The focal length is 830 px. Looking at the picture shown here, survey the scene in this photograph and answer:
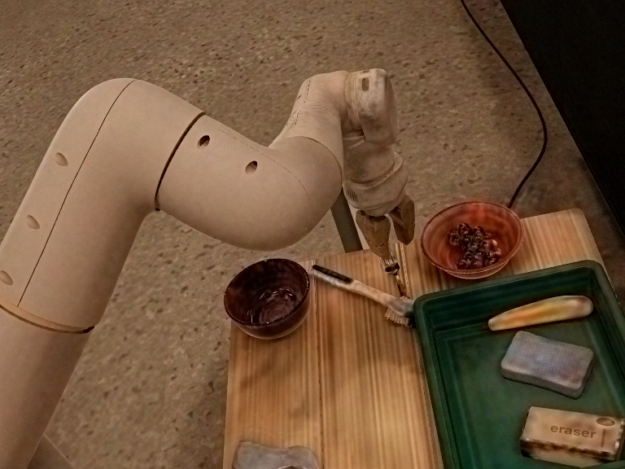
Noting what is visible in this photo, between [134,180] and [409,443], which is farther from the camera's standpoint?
[409,443]

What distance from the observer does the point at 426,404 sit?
115.5 centimetres

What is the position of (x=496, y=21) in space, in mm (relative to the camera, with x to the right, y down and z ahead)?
(591, -686, 2679)

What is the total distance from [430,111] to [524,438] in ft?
4.95

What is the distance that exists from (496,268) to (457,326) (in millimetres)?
112

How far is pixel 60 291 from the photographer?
759mm

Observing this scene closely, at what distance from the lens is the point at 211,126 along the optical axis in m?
0.76

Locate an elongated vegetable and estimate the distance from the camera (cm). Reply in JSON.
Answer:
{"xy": [586, 306], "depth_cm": 117.1}

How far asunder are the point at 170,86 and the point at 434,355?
198.9 centimetres

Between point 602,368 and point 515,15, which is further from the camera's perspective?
point 515,15

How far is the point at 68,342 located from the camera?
788 millimetres

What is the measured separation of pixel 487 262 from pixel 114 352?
1.09 m

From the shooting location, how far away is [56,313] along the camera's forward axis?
765 millimetres

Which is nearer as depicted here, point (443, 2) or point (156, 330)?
point (156, 330)

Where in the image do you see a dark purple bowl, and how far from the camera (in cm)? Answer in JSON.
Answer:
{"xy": [259, 293], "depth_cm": 137.2}

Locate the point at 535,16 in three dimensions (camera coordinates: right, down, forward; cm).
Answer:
(61.1, -59.5, 227.3)

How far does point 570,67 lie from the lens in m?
2.01

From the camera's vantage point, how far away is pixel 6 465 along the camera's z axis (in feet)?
2.64

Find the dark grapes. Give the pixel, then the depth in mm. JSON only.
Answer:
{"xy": [477, 240], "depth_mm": 1301}

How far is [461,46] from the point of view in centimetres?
262.6

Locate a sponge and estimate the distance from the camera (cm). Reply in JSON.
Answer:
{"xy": [556, 368], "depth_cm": 110.8}
